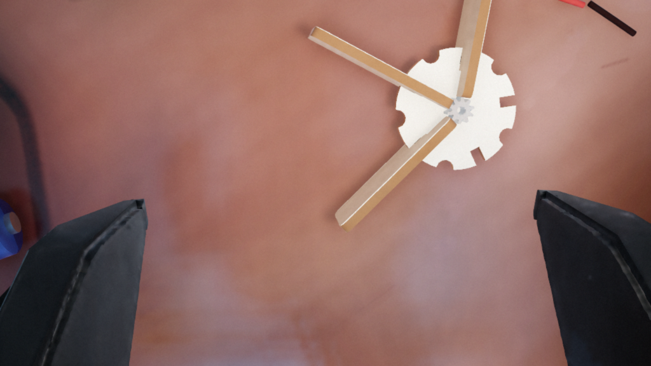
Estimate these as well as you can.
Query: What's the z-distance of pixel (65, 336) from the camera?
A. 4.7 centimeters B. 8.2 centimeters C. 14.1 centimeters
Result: B
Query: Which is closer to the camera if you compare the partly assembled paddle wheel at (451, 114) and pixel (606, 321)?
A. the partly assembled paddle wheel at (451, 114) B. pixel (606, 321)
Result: B
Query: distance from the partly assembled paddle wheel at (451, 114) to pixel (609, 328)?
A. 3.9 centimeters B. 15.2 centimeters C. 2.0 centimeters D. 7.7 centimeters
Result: D
